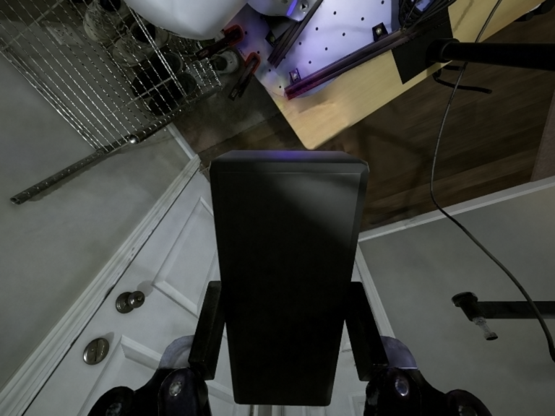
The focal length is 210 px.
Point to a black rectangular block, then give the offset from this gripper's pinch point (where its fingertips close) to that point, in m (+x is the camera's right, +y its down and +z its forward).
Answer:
(275, 331), offset (-0.005, 0.022, -0.011)

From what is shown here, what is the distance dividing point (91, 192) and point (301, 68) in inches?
30.23

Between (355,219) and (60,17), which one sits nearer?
(355,219)

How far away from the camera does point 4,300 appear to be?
46.8 centimetres

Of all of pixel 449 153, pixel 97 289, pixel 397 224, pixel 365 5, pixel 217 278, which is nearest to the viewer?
pixel 365 5

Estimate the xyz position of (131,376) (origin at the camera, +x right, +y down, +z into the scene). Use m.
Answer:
(-0.446, 0.514, 0.644)

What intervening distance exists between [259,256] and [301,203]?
31mm

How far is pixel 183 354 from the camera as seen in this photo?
85mm

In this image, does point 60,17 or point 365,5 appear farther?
point 60,17

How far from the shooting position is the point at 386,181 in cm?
148.1

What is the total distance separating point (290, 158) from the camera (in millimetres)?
83

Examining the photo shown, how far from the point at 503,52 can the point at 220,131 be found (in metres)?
1.211

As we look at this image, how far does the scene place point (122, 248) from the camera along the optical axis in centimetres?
73.0

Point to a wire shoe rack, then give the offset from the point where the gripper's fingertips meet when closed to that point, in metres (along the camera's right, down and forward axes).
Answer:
(140, 136), offset (-0.280, -0.188, 0.304)

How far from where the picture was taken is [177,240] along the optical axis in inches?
39.95

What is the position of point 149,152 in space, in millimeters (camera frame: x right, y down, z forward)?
(-616, -267, 1022)

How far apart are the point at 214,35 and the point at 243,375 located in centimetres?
23.2

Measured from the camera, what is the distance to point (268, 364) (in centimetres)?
12.1

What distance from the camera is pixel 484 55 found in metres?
0.331
